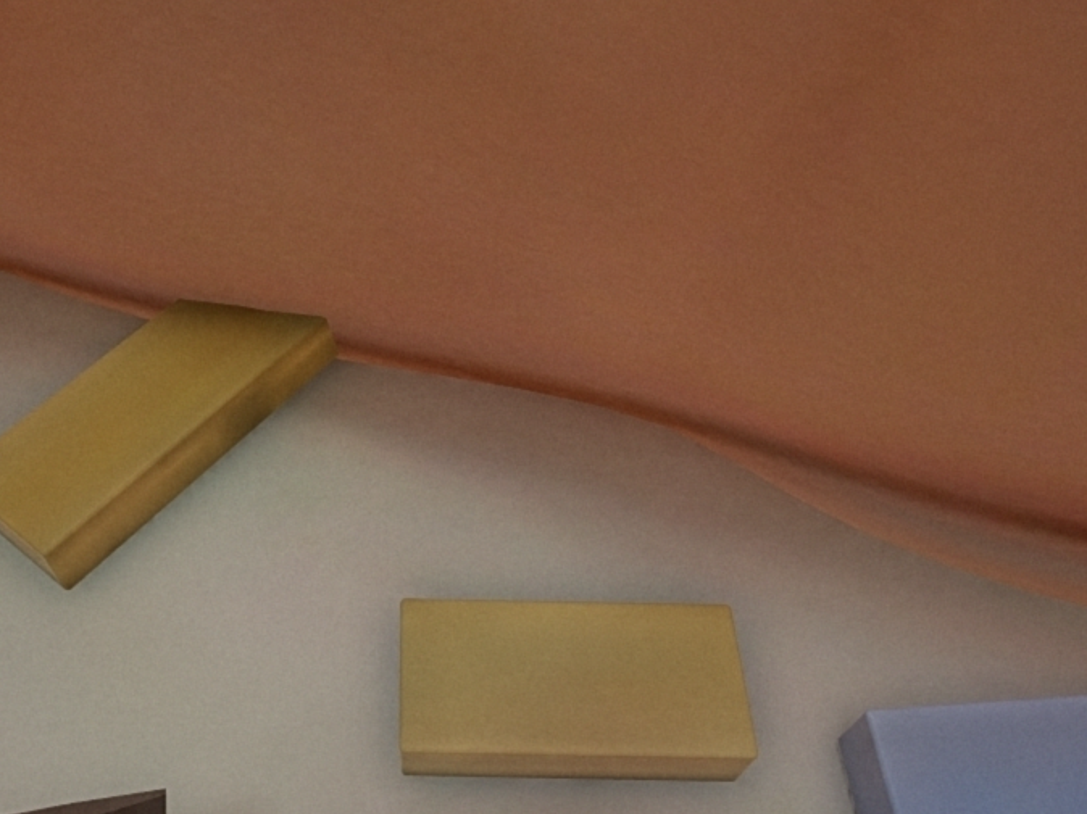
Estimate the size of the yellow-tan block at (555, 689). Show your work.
True size ≈ 5.7 cm
Endpoints: (400, 686), (746, 693)
Size in pixels = √((746 − 400)² + (693 − 686)²) = 346 px
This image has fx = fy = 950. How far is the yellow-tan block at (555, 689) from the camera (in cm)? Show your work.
Distance = focal length × true size ÷ size in pixels = 950 × 5.7 ÷ 346 = 15.7 cm
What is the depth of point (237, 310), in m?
0.201
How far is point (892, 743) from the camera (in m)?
0.151
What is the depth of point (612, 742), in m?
0.152
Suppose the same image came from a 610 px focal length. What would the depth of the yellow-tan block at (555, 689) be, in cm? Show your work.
Distance = focal length × true size ÷ size in pixels = 610 × 5.7 ÷ 346 = 10.0 cm
